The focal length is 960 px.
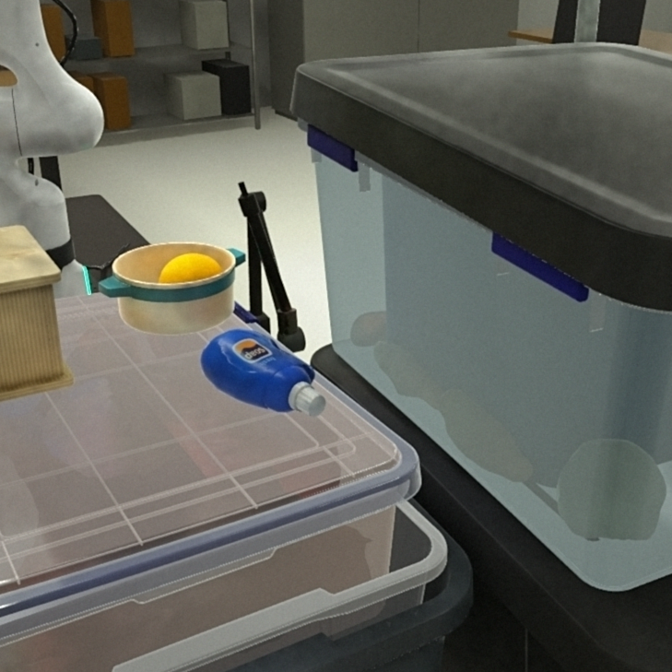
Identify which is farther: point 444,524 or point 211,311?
point 211,311

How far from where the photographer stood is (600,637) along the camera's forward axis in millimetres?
660

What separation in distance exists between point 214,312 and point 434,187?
34.5 centimetres

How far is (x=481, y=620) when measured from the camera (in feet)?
2.788

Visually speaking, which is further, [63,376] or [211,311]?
[211,311]

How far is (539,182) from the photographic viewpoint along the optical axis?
0.609 metres

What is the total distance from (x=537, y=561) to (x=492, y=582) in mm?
47

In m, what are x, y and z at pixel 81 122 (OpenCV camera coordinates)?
(-0.389, -0.328, 1.487)

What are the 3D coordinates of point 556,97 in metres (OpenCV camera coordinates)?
(0.196, -0.212, 0.846)

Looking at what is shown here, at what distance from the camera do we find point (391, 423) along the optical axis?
0.906m

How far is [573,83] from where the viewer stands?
2.952ft

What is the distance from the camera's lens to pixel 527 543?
75.0 centimetres

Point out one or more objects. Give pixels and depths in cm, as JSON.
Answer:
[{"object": "dark lid", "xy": [501, 144], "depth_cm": 69.7}, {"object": "cream container", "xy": [182, 307], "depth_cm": 95.5}]

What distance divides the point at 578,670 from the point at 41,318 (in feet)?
1.724

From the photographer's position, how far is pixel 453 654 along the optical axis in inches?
36.38

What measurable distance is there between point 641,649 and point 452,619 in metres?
0.139

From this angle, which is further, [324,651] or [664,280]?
[324,651]

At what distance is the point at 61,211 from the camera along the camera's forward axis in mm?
1554
